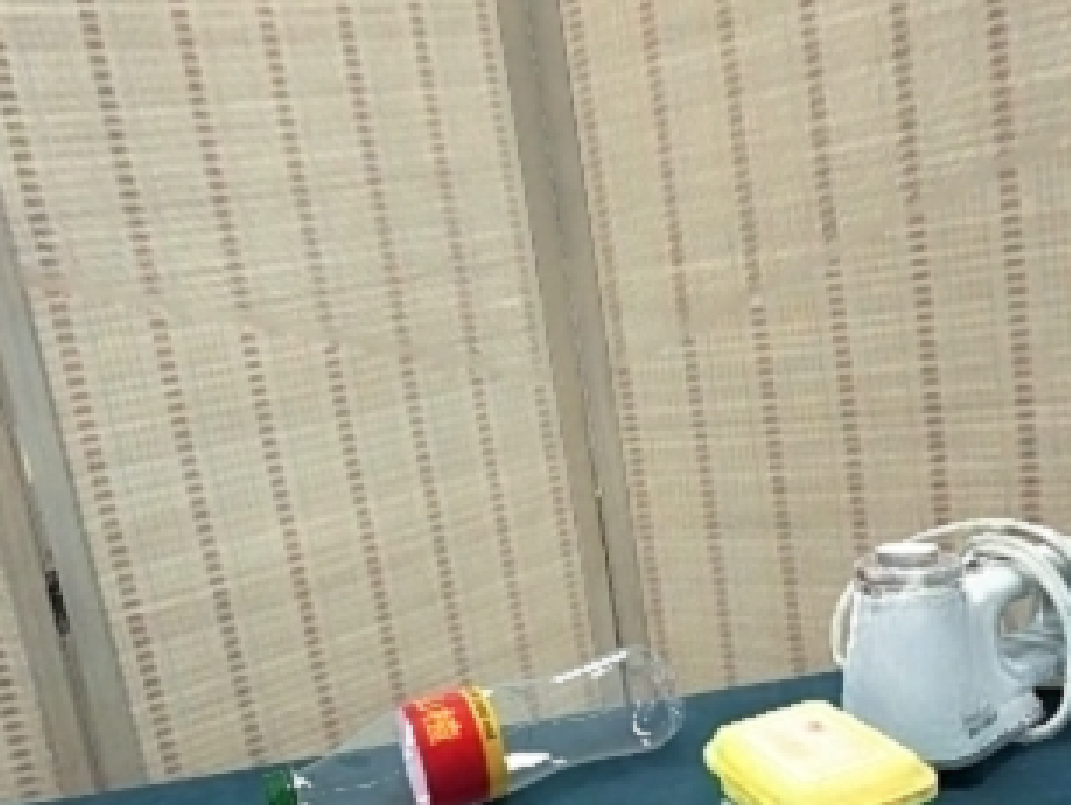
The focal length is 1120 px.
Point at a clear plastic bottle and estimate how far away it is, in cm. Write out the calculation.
Pixel: (638, 712)
Opposite edges: (290, 795), (671, 691)
Apparent size = sqrt((671 - 290)^2 + (795 - 691)^2) = 395 px
Actual size: about 21.6 cm
Distance from the camera = focal length * actual size / apparent size = 1120 * 21.6 / 395 = 61.2 cm
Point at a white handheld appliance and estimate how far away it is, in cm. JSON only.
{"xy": [939, 656], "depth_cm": 55.7}
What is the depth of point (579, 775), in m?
0.644
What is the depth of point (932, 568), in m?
0.557
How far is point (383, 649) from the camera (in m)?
0.938
